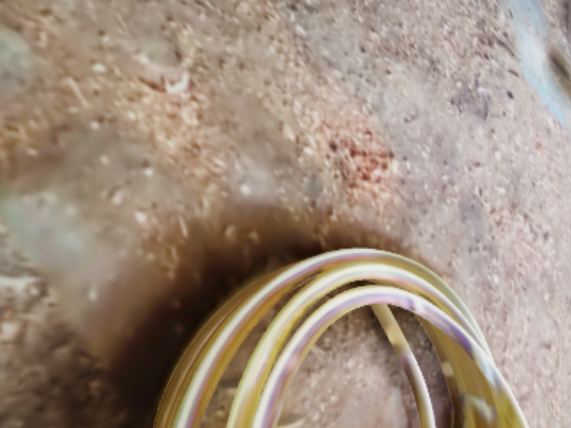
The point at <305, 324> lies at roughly 26.4 cm from the camera.
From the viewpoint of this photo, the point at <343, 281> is 29.7 cm away.
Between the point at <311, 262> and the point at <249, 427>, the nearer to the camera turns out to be the point at <249, 427>.
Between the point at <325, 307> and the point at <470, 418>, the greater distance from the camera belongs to the point at <470, 418>.
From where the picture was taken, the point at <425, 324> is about 39.9 cm away.
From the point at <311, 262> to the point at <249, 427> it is 11.0 cm.
